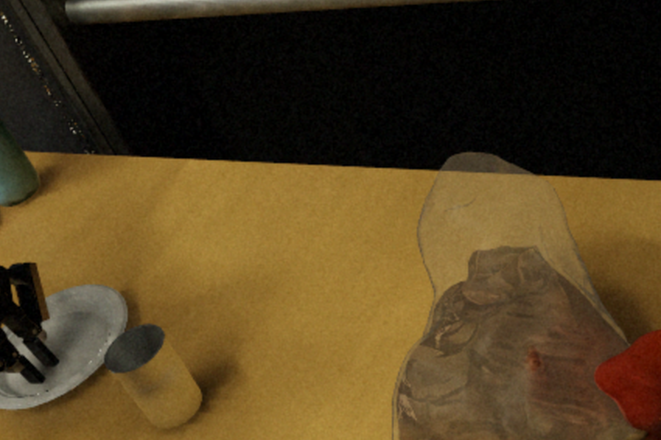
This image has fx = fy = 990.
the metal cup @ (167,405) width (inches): 2.1
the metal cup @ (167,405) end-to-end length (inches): 3.8
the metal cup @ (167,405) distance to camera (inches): 34.5
